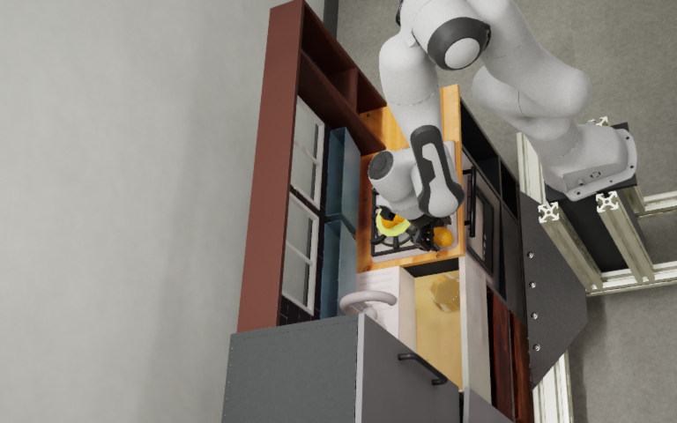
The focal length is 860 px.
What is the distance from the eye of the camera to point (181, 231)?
2.36m

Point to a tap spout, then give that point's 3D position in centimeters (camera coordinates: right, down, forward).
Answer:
[382, 295], at (9.8, 18.8, 192.9)

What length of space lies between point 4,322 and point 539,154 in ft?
3.96

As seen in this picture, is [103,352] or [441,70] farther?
[441,70]

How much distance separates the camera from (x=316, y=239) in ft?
6.86

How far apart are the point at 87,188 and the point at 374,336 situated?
2.818ft

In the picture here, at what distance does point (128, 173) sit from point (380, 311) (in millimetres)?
731

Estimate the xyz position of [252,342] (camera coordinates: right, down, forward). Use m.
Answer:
(-0.166, 0.253, 1.672)

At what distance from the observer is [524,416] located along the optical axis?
232.4 centimetres

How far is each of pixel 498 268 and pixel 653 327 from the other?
0.45 meters

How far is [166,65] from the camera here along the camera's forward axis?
244.4 cm

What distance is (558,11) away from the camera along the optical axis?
10.013 feet

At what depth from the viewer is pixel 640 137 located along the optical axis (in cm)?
267.5

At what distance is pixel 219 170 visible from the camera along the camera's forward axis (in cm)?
258.4

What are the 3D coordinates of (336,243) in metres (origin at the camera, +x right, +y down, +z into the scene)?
(-0.006, 0.081, 2.182)

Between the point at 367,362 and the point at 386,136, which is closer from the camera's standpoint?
the point at 367,362

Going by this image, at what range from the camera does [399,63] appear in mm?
1595

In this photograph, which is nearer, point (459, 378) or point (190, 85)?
point (459, 378)
